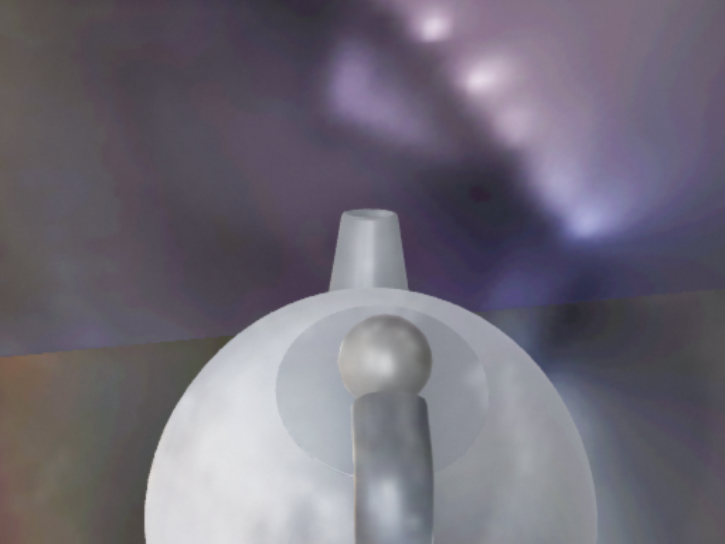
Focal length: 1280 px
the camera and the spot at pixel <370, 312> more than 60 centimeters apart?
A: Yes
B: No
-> B: No
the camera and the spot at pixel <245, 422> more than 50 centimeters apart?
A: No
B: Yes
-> A: No
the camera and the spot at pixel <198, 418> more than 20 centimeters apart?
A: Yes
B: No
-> A: Yes
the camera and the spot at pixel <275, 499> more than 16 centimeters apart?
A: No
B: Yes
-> B: Yes
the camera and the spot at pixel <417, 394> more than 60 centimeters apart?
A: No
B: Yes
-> A: No
